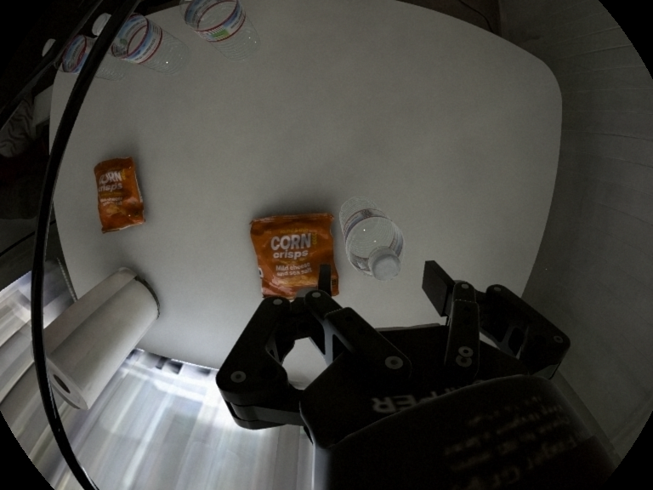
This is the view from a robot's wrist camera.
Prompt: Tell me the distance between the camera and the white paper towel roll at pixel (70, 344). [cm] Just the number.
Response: 22.5

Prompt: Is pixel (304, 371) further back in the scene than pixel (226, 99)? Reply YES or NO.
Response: YES

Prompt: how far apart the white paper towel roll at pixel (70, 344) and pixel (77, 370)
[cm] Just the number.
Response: 4.5

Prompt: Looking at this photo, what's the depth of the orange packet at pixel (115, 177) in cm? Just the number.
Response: 33.2

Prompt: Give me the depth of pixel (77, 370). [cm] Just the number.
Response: 21.0

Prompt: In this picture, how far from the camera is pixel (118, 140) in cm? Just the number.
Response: 34.1

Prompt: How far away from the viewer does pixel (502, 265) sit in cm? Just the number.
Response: 44.2

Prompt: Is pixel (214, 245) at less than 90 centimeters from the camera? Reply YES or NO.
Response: YES

